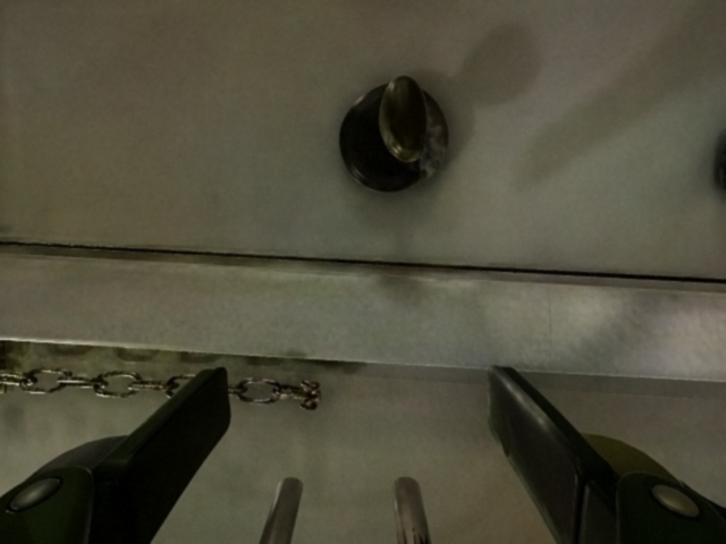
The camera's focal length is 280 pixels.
> the depth at the door chain link near 24,387?
Estimated at 145 millimetres.
> The surface at 162,479 closer than 100 millimetres to the lens?
Yep
> Estimate depth: the surface at 373,137.
Around 135 millimetres.
> How far off is the surface at 238,525 from whoever took this picture?
I'd say 170 millimetres.
